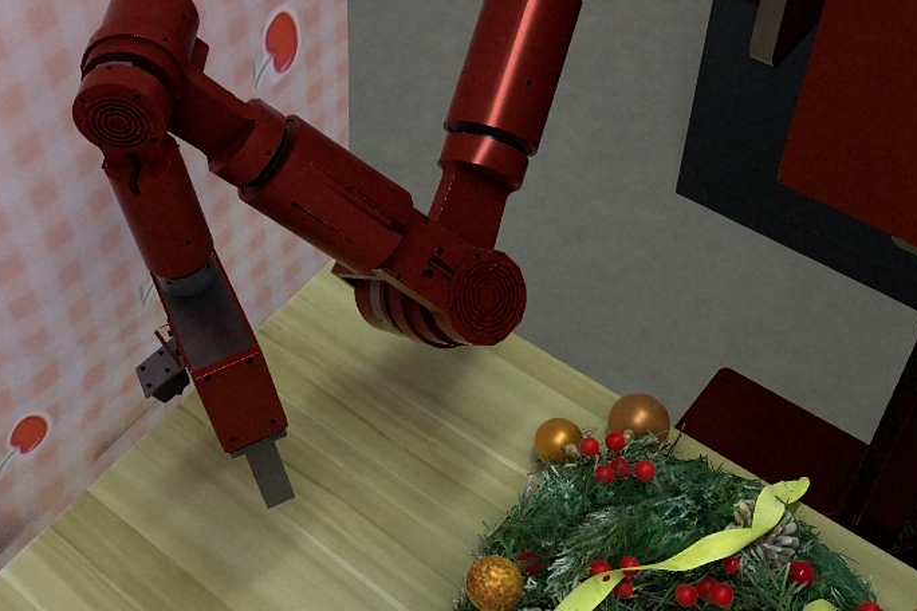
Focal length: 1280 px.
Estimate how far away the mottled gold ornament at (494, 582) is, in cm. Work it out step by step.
Actual size ≈ 3.9 cm
Edge pixels: (465, 580), (523, 585)
Size in pixels = √((523 - 465)² + (585 - 580)²) = 58 px
Distance = focal length · actual size / size in pixels = 1280 · 3.9 / 58 = 86.1 cm
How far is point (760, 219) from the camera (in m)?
2.08
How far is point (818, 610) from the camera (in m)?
0.83
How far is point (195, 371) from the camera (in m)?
0.73
